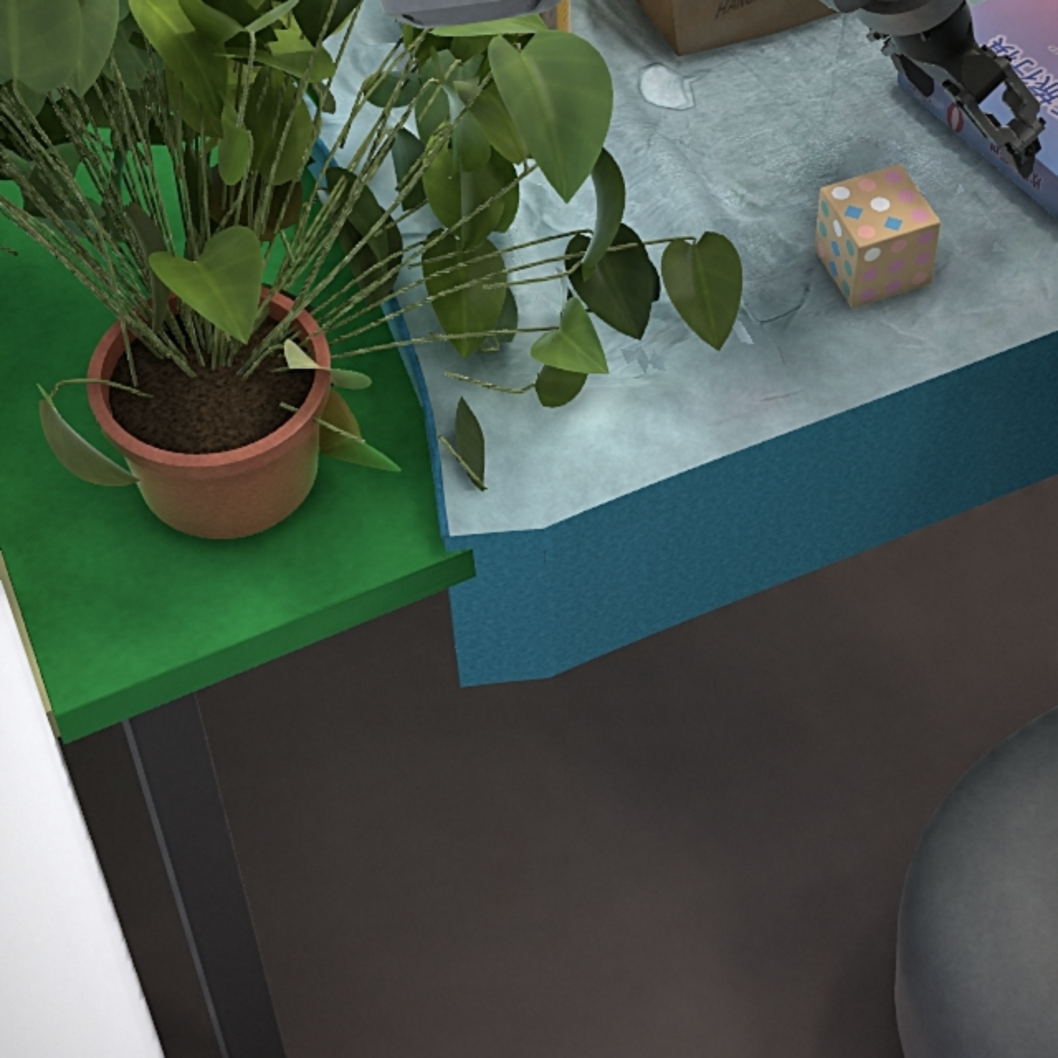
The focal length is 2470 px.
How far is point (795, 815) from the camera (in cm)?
219.2
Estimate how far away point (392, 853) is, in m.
2.18
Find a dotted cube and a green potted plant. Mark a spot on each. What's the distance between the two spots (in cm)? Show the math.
Dotted cube: pixel (898, 237), depth ≈ 151.3 cm
Green potted plant: pixel (215, 397), depth ≈ 141.8 cm
Difference in the image plane ≈ 41.9 cm
Depth difference = 151.3 − 141.8 = 9.5 cm
Total distance = √(difference in the image plane² + depth difference²) = √(41.9² + 9.5²) = 43.0 cm
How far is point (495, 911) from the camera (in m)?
2.14
